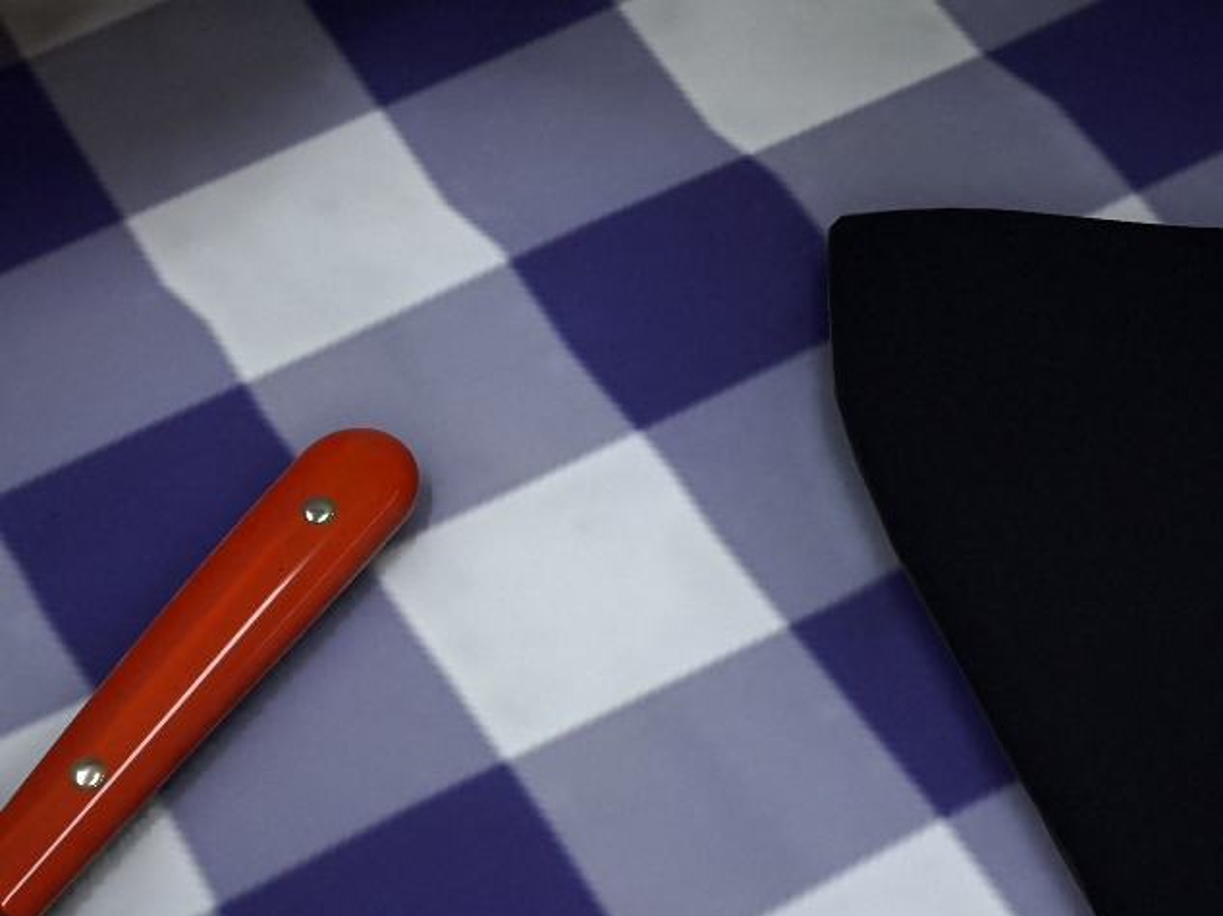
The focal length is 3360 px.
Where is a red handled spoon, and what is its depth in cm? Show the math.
Location: (184, 695)
Opposite edges: (144, 632), (231, 710)
Apparent span = sqrt((231 - 144)^2 + (710 - 632)^2) = 117 px
Actual span: about 1.6 cm
Depth = focal length * actual span / apparent span = 3360 * 1.6 / 117 = 45.9 cm
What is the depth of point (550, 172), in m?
0.524
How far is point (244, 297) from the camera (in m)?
0.512
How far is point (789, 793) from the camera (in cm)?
45.0
